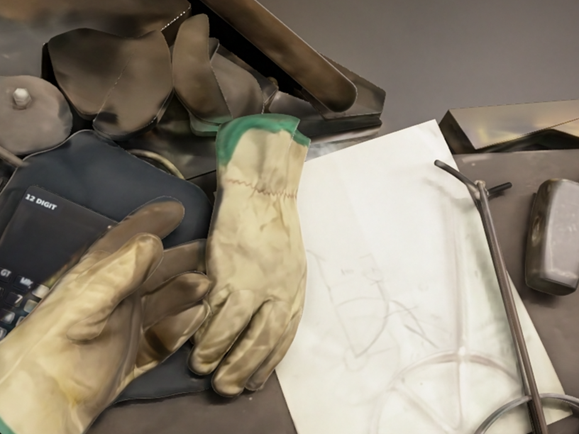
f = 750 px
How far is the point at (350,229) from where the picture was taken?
27.3 inches
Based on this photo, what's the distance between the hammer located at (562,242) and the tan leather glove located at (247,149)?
11.5 inches
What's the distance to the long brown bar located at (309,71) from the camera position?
27.5 inches
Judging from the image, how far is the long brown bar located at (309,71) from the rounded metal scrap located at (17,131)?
10.6 inches
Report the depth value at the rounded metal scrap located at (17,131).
25.3 inches
